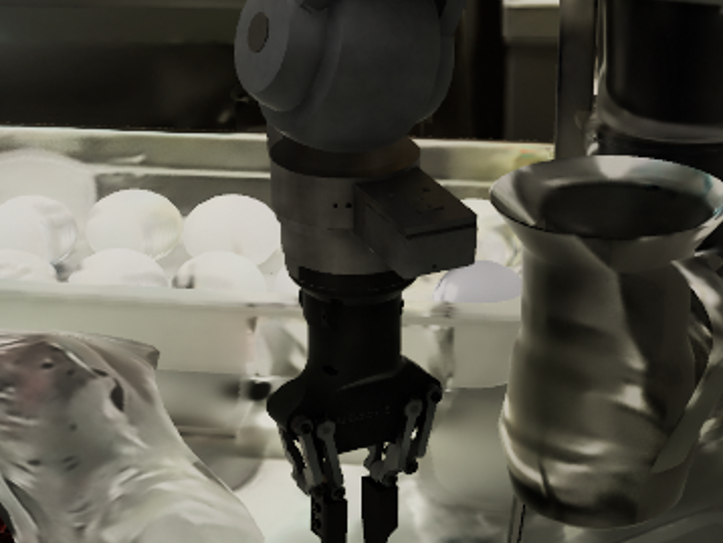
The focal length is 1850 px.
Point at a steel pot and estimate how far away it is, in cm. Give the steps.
Pixel: (616, 386)
Opposite edges: (612, 155), (628, 526)
Span in pixels = sqrt((628 - 612)^2 + (526 - 155)^2) = 371 px
Real span: about 22.2 cm
Depth = focal length * real span / span in pixels = 1850 * 22.2 / 371 = 110.7 cm
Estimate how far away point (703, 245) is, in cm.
116.0
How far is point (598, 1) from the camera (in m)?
1.141
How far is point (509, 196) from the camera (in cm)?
107.9
